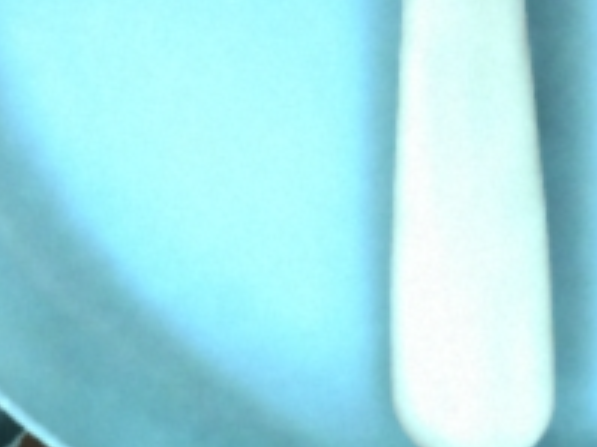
Query: distance from camera to the white spoon located at (469, 13), in millimetres? Digits only.
Result: 195
Query: How far is it from the white spoon located at (469, 13) over to the point at (250, 439), in millimetres? Digits only.
Result: 67
Query: What is the depth value of the point at (403, 145), in millimetres? Digits only.
Result: 202
